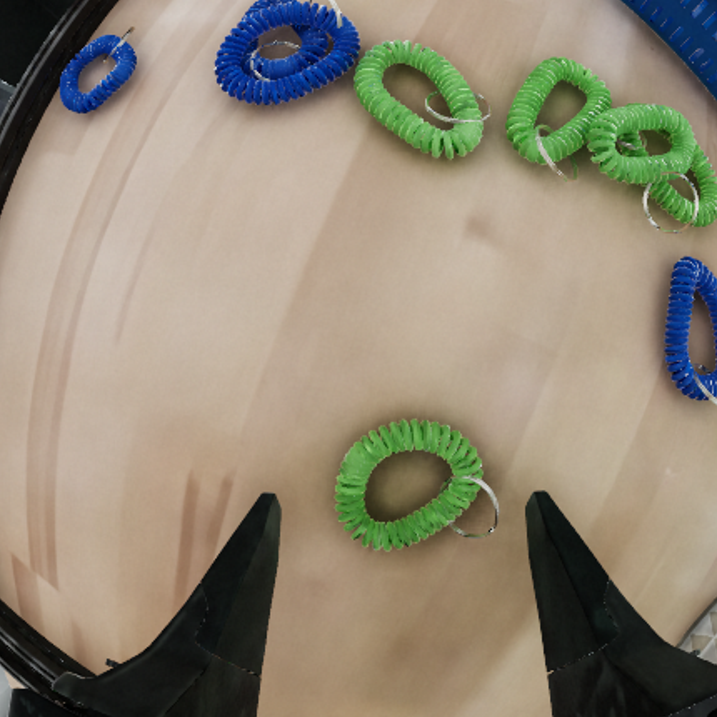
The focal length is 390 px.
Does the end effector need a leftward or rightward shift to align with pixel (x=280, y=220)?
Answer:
left
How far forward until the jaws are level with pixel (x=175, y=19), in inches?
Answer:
6.0
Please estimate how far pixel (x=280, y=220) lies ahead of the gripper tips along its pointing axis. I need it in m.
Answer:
0.076
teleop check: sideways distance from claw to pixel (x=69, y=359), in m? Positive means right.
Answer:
-0.148
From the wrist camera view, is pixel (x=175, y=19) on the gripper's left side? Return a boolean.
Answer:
True
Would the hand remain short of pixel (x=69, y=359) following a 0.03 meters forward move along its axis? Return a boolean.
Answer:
True
